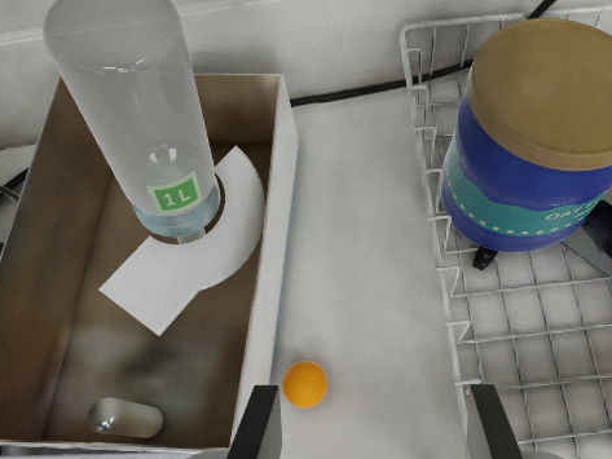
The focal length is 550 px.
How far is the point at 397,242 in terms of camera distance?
55.9cm

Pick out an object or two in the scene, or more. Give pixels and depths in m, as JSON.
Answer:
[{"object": "clear bottle", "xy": [136, 131], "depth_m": 0.333}, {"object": "rounded cylinder", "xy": [110, 414], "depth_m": 0.438}]

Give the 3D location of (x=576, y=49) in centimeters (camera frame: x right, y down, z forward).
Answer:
(22.7, -15.1, 43.2)

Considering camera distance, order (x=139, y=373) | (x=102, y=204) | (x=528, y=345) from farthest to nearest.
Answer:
(x=102, y=204), (x=139, y=373), (x=528, y=345)

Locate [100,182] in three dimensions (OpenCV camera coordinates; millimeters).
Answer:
(-211, -50, 604)

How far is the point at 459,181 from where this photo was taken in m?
0.489

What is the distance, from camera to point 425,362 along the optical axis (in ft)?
1.673

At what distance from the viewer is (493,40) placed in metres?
0.442

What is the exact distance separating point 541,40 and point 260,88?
0.846 feet

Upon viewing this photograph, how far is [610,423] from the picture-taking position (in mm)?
463

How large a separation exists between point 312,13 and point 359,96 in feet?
0.424

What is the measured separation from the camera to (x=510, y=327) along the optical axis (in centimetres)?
50.7

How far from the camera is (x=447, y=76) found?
2.060 ft

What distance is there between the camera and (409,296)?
1.757ft

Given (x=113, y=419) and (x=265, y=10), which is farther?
(x=265, y=10)

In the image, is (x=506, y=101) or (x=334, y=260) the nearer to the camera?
(x=506, y=101)

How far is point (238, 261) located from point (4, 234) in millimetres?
295

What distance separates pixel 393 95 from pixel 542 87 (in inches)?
9.18
